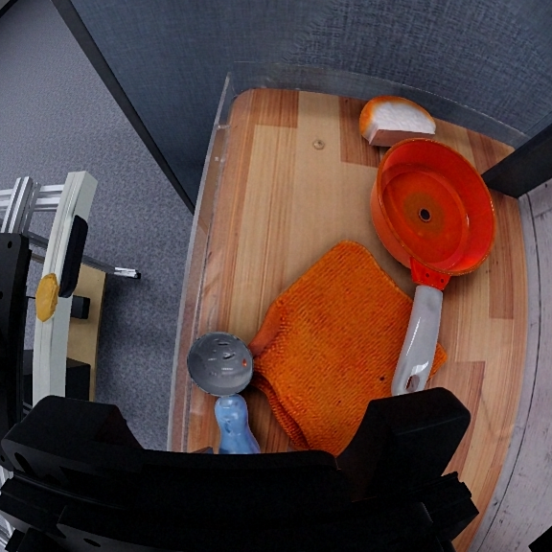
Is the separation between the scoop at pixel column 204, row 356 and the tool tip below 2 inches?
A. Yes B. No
B. No
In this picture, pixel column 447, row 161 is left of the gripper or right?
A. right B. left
A. right
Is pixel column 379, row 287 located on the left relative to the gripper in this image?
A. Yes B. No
B. No
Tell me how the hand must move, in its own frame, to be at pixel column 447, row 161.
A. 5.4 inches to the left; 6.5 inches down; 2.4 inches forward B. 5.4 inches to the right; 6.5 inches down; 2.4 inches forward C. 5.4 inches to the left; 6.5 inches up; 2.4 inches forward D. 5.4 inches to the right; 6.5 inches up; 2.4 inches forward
D. 5.4 inches to the right; 6.5 inches up; 2.4 inches forward
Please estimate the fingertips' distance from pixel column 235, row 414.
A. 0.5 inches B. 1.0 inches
B. 1.0 inches
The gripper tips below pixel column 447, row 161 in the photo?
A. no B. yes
B. yes
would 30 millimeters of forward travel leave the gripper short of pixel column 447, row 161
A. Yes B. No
A. Yes
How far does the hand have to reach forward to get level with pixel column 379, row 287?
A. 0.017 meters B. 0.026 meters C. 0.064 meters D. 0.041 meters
D. 0.041 meters
